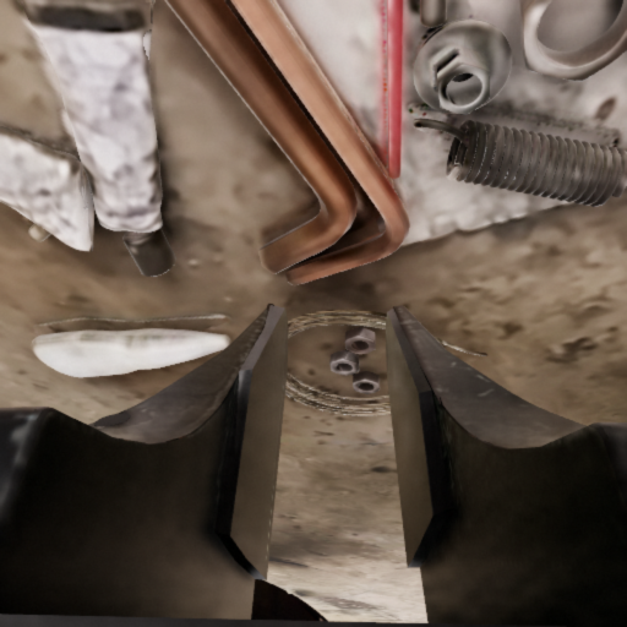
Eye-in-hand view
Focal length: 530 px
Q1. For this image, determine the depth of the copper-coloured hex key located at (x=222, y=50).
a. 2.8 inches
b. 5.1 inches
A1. b

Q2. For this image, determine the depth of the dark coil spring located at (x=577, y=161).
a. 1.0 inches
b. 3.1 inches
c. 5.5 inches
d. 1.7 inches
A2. c

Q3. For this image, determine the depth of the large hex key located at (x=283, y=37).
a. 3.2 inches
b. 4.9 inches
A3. b

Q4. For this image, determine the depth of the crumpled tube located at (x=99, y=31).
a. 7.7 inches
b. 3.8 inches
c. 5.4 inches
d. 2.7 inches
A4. c

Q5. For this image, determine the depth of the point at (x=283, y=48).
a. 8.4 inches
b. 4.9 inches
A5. b

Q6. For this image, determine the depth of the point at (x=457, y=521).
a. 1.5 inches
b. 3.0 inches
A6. b

